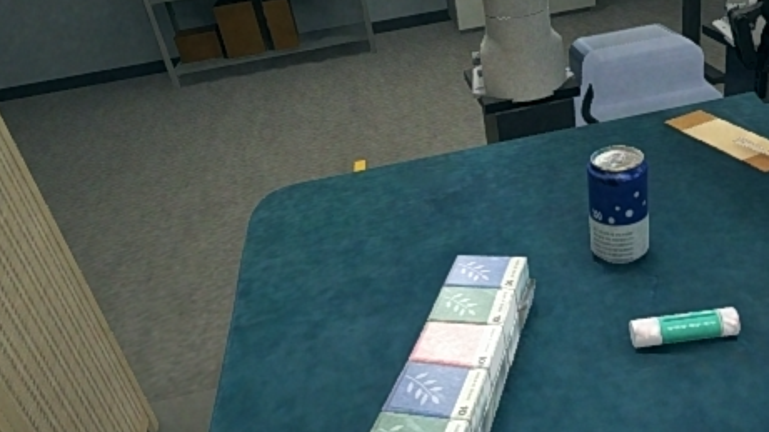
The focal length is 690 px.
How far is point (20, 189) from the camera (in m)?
1.300
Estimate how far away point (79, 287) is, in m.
1.449
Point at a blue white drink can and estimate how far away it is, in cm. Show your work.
Position in the image: (628, 222)
Opposite edges: (618, 145), (618, 263)
Apparent size = 263 - 145 = 118 px
Physical size ~ 12.7 cm
Distance = focal length * physical size / apparent size = 690 * 12.7 / 118 = 74.3 cm
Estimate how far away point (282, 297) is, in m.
0.783
